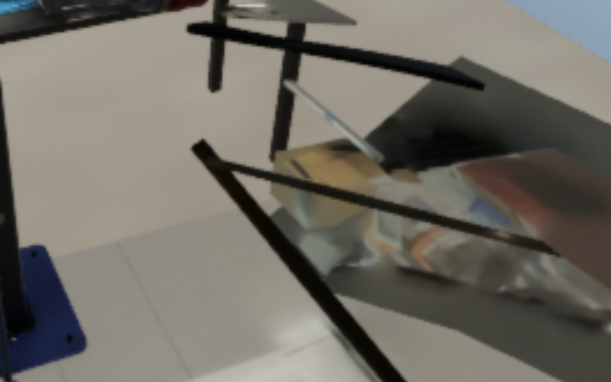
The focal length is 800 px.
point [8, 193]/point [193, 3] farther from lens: point [8, 193]
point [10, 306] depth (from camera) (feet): 6.5
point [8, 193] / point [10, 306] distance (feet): 1.2
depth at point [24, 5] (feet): 6.2
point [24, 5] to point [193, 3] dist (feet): 2.1
